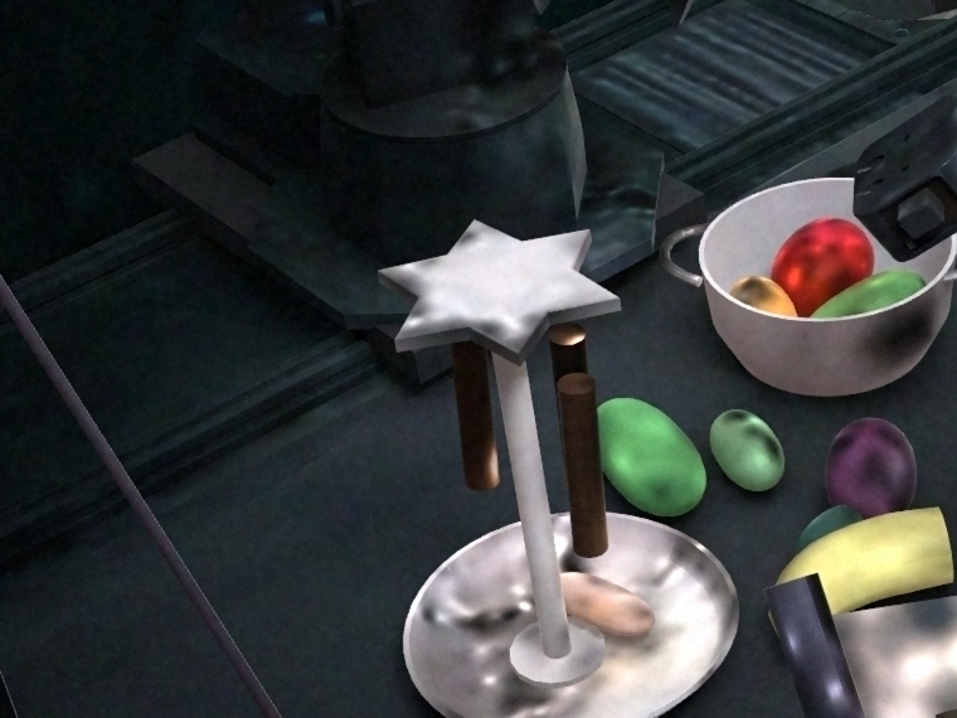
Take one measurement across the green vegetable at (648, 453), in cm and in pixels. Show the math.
Actual size ≈ 4.0 cm
Endpoints: (615, 487), (677, 425)
Size in pixels = √((677 - 615)² + (487 - 425)²) = 88 px
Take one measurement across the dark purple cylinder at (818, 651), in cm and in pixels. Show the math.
Actual size ≈ 1.9 cm
Endpoints: (787, 662), (842, 644)
Size in pixels = √((842 - 787)² + (662 - 644)²) = 58 px
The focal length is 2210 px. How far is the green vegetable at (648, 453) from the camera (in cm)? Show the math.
Distance from the camera = focal length × actual size / size in pixels = 2210 × 4.0 / 88 = 100.5 cm
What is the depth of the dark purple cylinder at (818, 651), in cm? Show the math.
Distance from the camera = focal length × actual size / size in pixels = 2210 × 1.9 / 58 = 72.4 cm
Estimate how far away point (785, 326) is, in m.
1.01
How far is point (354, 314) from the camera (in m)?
1.07
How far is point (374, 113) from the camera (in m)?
1.07
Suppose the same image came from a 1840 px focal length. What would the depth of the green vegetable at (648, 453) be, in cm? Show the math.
Distance from the camera = focal length × actual size / size in pixels = 1840 × 4.0 / 88 = 83.6 cm
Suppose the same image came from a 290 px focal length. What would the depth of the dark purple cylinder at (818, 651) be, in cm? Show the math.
Distance from the camera = focal length × actual size / size in pixels = 290 × 1.9 / 58 = 9.5 cm
